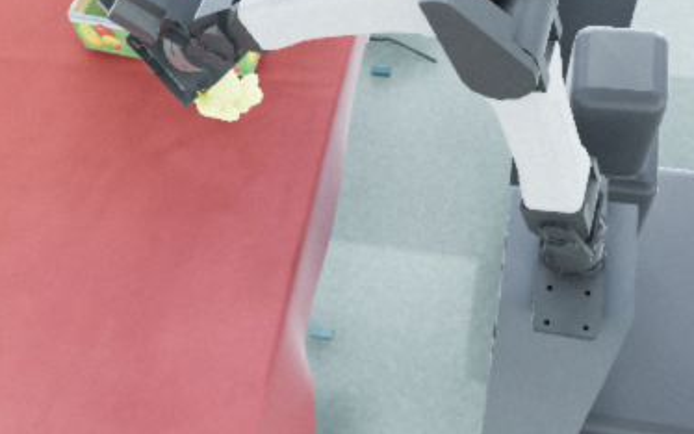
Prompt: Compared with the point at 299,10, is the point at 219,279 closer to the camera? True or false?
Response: False.

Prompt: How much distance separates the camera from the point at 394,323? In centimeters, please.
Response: 183 centimetres.

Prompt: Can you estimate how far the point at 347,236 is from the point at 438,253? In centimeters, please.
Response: 19 centimetres.

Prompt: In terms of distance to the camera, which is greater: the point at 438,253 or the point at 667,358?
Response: The point at 438,253.

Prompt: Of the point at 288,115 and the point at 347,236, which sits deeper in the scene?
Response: The point at 347,236.

